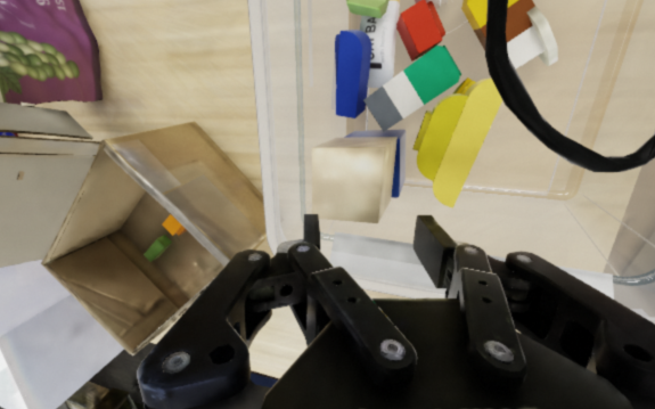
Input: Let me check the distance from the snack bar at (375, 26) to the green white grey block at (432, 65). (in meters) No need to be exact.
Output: The distance from the snack bar at (375, 26) to the green white grey block at (432, 65) is 0.06 meters.
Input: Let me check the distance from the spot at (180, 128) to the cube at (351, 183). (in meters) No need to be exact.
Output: The distance from the spot at (180, 128) to the cube at (351, 183) is 0.22 meters.
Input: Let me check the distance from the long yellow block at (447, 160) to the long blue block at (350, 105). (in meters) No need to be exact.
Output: The distance from the long yellow block at (447, 160) to the long blue block at (350, 105) is 0.09 meters.
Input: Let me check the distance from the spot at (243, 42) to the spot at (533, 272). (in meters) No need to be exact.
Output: The distance from the spot at (243, 42) to the spot at (533, 272) is 0.31 meters.
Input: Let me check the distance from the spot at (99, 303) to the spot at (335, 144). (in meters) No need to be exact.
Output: The distance from the spot at (99, 303) to the spot at (335, 144) is 0.37 meters.
